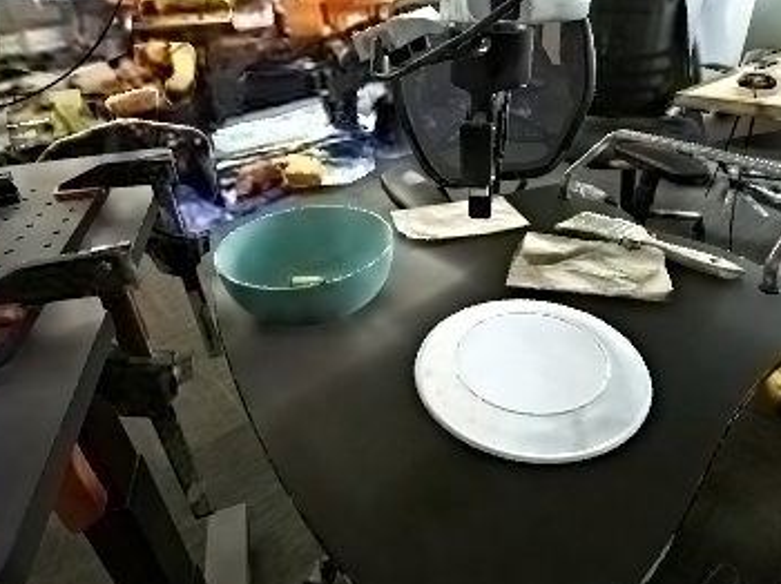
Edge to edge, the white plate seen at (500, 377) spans 187mm.
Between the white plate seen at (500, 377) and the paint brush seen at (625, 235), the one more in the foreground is the white plate.
